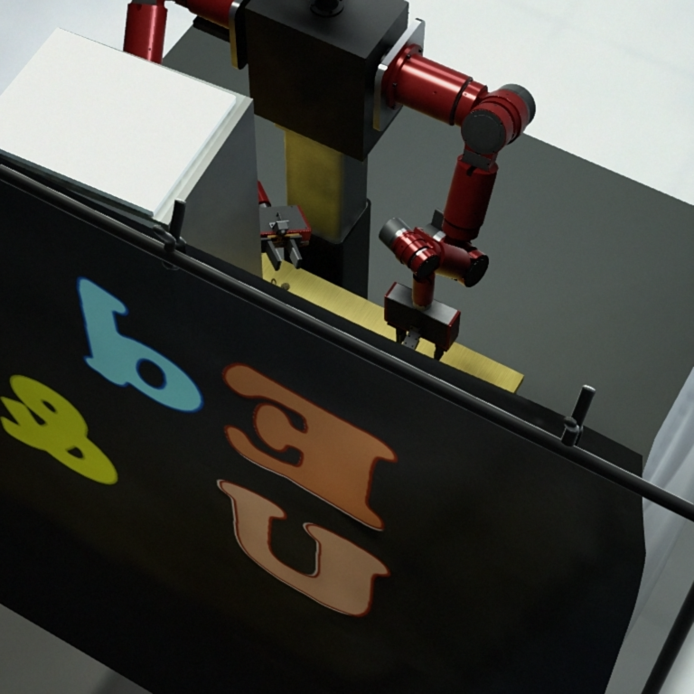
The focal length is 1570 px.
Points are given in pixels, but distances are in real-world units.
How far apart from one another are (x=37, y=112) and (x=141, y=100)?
0.590ft

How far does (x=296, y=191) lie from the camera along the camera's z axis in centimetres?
362.0

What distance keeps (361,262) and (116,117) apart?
127.0cm

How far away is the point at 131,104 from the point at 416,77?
68.9 centimetres

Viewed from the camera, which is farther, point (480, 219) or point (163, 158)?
point (480, 219)

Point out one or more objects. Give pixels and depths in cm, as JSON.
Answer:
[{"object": "white flat panel", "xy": [141, 156], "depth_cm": 267.0}]

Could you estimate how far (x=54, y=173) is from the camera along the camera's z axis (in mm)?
2656

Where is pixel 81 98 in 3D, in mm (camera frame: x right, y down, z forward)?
(-462, -432, 2740)

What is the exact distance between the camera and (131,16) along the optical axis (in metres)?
3.304

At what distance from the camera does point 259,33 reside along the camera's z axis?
3226 mm

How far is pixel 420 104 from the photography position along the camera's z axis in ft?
10.465

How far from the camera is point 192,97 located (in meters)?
2.746

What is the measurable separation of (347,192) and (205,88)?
2.881 feet

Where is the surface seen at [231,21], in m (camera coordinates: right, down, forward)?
(-0.237, -0.670, 3.235)

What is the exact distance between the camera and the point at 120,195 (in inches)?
103.27

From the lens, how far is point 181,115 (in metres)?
2.722

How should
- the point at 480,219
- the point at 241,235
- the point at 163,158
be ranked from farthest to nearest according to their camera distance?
the point at 480,219, the point at 241,235, the point at 163,158

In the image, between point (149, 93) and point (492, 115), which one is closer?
point (149, 93)
